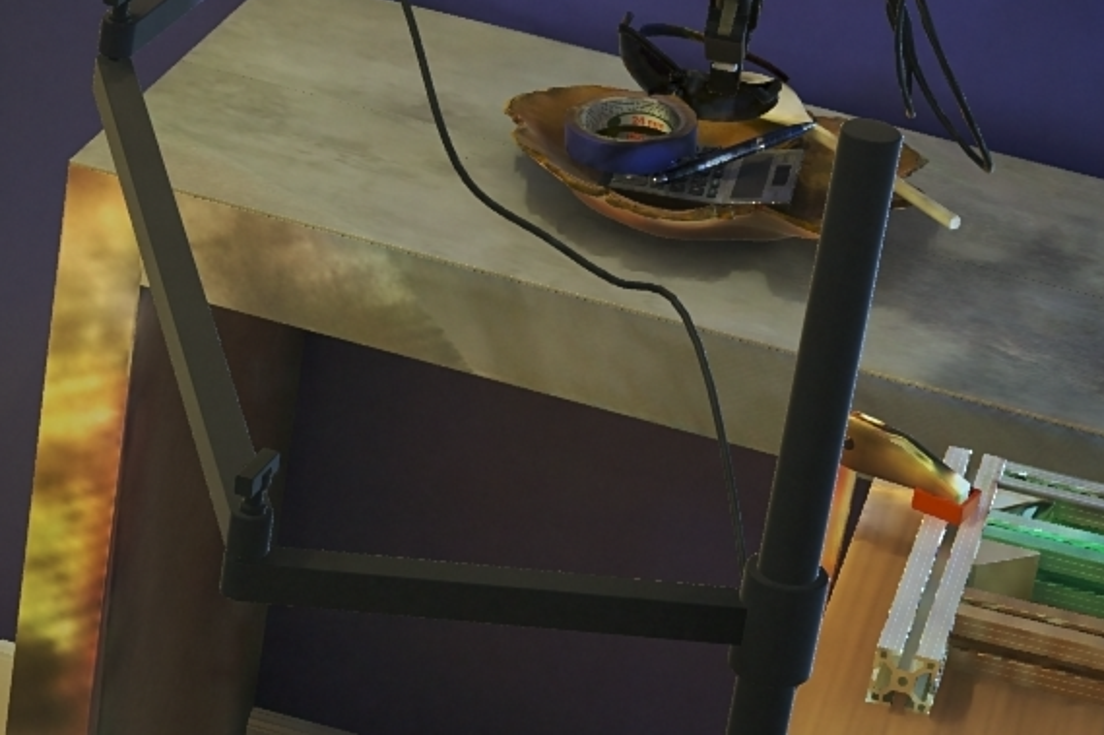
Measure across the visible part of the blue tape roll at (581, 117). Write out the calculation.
Real size ≈ 9.6 cm
Opposite edges: (565, 132), (696, 132)
Size in the image = 696 - 565 = 131 px
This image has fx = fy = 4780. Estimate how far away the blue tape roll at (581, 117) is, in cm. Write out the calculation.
Depth = focal length · real size / size in the image = 4780 · 9.6 / 131 = 350.3 cm
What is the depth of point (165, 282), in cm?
249.9
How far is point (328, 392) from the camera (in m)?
3.956
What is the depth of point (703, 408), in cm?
336.3
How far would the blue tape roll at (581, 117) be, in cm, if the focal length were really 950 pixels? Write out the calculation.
Depth = focal length · real size / size in the image = 950 · 9.6 / 131 = 69.6 cm
